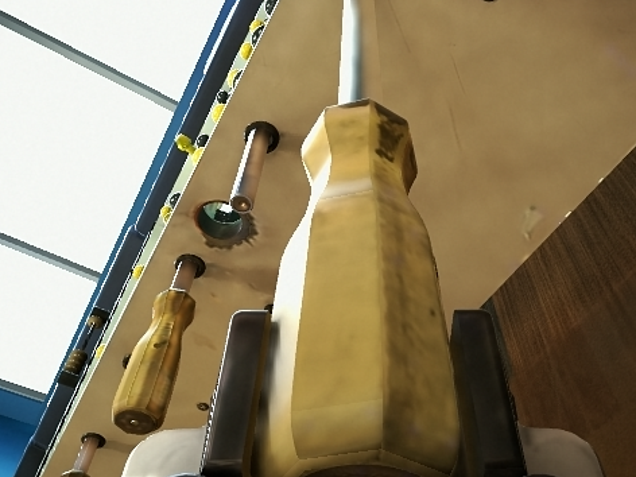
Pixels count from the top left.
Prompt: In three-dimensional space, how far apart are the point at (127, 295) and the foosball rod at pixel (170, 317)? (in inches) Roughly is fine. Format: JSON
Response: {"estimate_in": 30}

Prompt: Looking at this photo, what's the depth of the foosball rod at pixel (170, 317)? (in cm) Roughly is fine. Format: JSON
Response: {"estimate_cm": 49}

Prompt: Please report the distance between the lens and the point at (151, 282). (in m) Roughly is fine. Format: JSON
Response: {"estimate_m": 0.58}

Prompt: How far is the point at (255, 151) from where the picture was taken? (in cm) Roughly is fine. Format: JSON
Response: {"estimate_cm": 45}

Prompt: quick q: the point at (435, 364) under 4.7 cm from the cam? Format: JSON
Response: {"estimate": false}

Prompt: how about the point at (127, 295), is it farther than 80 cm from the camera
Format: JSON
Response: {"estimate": true}

